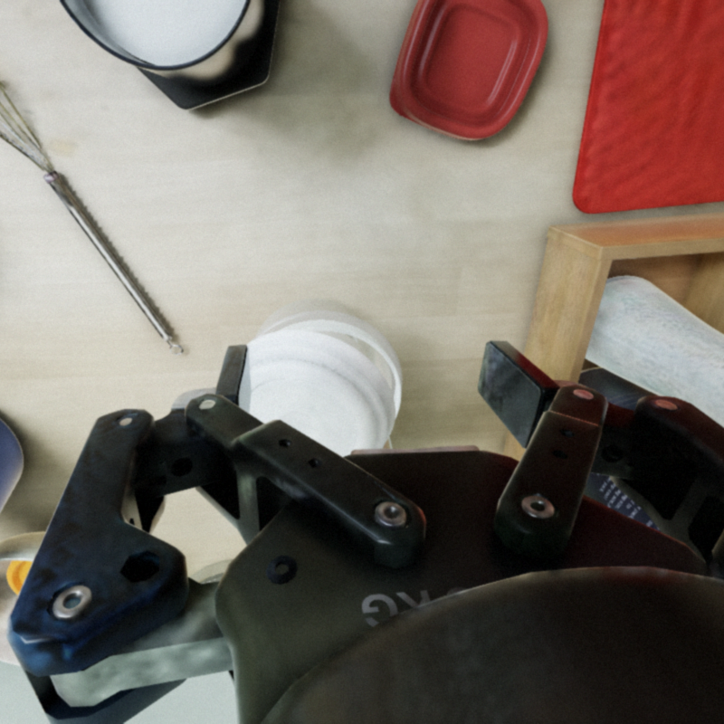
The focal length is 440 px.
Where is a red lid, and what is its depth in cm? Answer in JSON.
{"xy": [497, 63], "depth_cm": 22.3}
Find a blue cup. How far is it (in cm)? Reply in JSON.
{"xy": [1, 451], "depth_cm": 29.7}
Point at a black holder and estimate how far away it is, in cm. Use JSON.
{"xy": [235, 71], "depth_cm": 20.7}
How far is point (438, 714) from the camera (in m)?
0.035
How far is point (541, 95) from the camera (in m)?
0.236
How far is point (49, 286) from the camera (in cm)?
27.2
